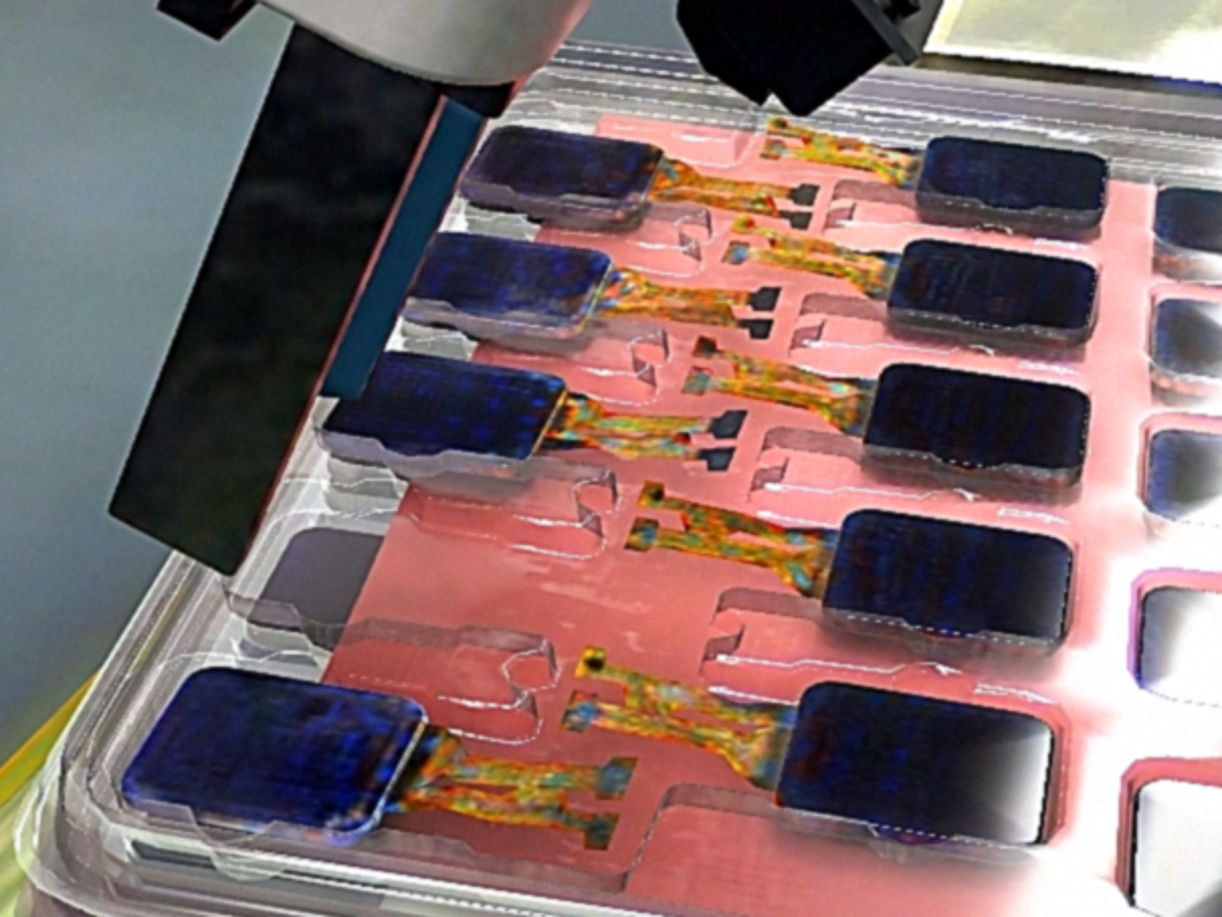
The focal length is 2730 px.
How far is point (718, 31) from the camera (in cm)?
33.4
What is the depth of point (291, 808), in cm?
38.4
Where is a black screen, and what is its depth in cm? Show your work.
Location: (938, 584)
Edge pixels: (630, 532), (1068, 597)
Apparent span = sqrt((1068 - 630)^2 + (597 - 532)^2) = 443 px
True span ≈ 7.1 cm
Distance = focal length * true span / apparent span = 2730 * 7.1 / 443 = 43.8 cm
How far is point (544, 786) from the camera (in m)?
0.386
